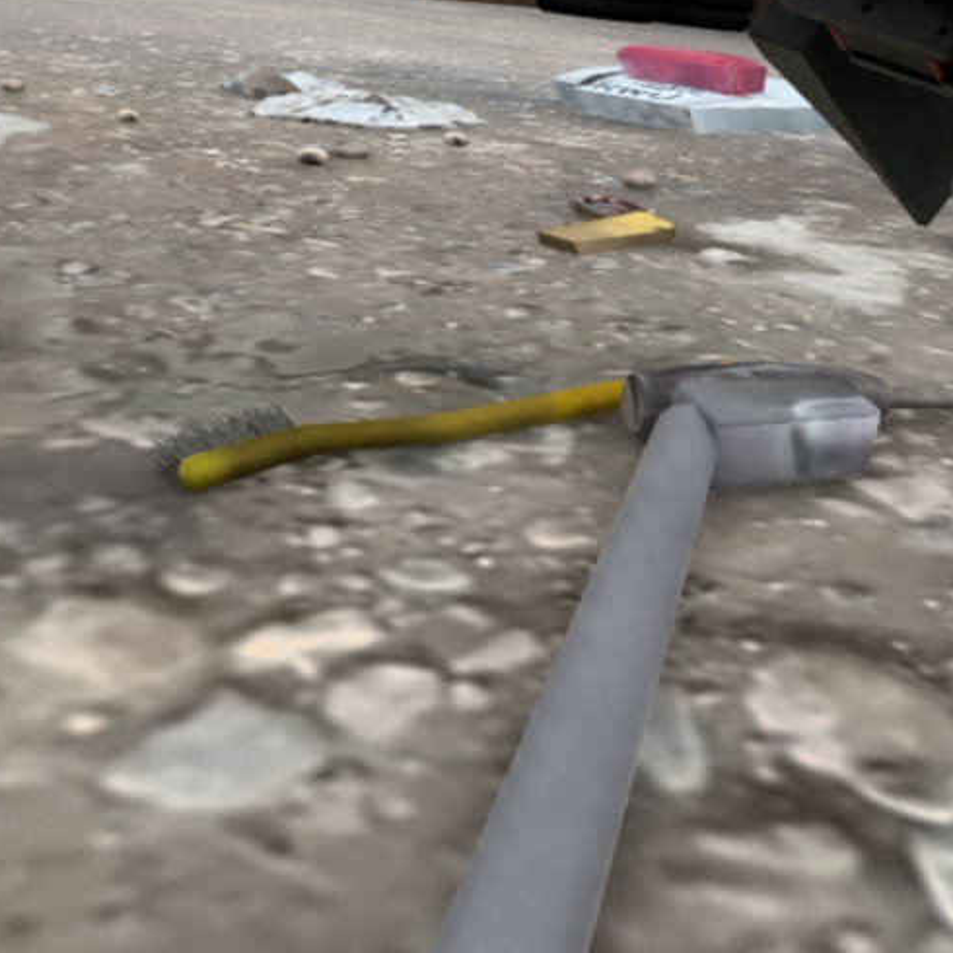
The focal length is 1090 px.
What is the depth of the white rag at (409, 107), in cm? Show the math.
Actual span ~ 21.6 cm
Edges: (282, 95), (478, 114)
Span in the image = sqrt((478 - 282)**2 + (114 - 95)**2) = 197 px
Distance = focal length * actual span / span in the image = 1090 * 21.6 / 197 = 119.5 cm
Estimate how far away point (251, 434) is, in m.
0.35
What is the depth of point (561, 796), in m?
0.19
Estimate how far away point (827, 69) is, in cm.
26.2
